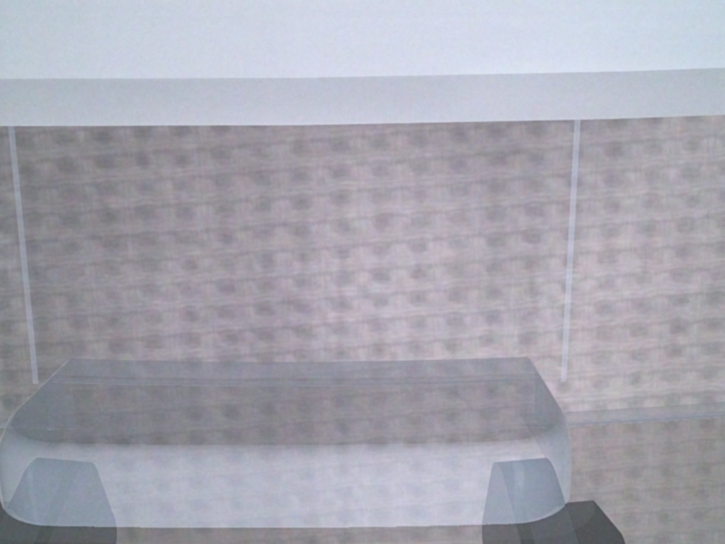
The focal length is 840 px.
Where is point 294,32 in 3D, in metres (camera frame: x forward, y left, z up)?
(0.033, 0.003, 0.009)

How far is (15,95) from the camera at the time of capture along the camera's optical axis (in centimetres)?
3.4

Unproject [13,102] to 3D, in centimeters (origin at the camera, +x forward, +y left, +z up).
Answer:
(3.4, 1.4, 0.7)

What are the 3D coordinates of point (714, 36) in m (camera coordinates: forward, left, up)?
(0.033, -0.014, 0.009)

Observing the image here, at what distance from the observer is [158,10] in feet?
0.11

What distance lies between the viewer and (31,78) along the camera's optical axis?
0.109 feet

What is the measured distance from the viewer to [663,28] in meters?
0.03

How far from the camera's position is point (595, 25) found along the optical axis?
0.03m

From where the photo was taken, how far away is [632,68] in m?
0.03

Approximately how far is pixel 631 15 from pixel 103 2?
21 millimetres

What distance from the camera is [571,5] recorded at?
0.107 feet

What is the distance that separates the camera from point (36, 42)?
0.03 metres

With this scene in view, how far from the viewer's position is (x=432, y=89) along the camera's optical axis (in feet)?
0.11
